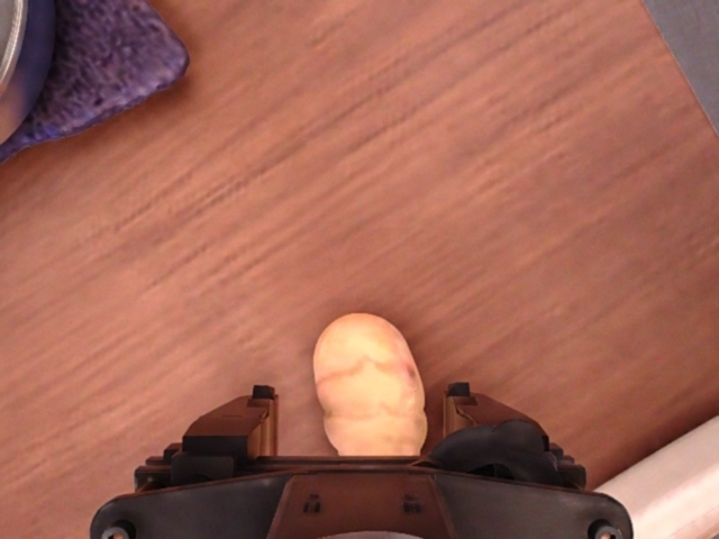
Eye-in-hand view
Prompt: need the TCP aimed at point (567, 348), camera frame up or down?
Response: up

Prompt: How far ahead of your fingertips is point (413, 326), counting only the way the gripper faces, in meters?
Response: approximately 0.006 metres

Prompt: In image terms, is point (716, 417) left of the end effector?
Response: no

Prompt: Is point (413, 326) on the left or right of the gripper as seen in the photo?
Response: right

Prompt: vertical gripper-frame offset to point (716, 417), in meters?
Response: 0.003 metres up

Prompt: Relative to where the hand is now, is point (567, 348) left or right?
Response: right

